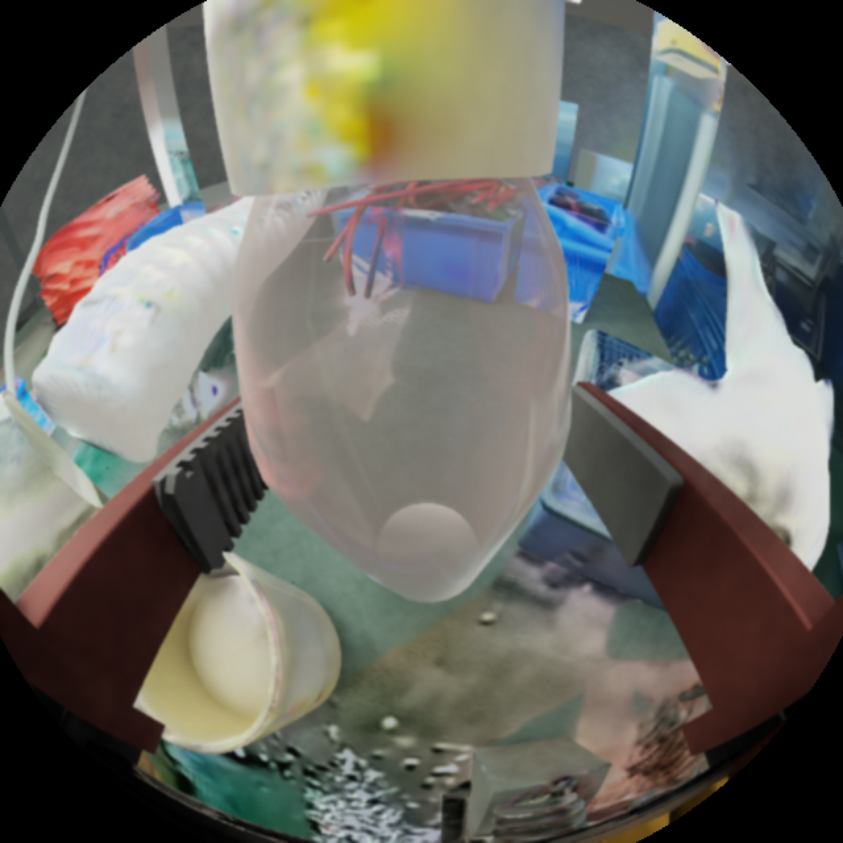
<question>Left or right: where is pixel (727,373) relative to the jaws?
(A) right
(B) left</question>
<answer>A</answer>
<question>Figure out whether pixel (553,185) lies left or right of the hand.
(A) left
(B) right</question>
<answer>B</answer>
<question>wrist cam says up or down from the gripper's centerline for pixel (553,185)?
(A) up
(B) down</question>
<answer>A</answer>
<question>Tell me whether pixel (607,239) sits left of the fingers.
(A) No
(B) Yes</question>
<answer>A</answer>
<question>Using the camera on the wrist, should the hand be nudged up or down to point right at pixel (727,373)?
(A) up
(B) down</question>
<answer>A</answer>
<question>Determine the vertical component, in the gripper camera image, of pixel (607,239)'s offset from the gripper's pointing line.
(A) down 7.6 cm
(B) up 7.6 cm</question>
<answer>B</answer>
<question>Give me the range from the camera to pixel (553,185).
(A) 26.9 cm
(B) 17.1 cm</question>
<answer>A</answer>
